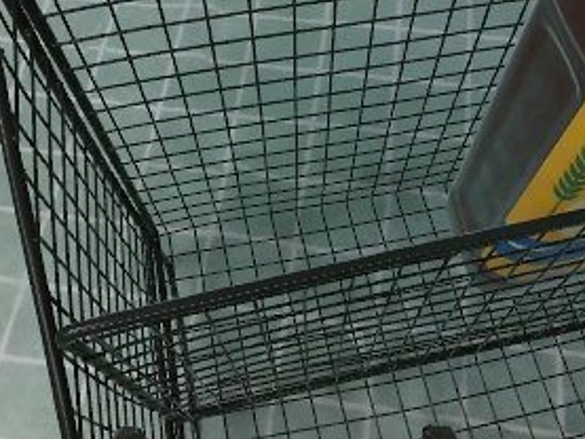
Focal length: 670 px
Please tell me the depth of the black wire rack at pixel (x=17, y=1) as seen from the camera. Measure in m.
0.171 m
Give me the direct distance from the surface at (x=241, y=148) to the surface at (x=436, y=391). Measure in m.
0.172 m
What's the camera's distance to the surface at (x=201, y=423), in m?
0.338 m
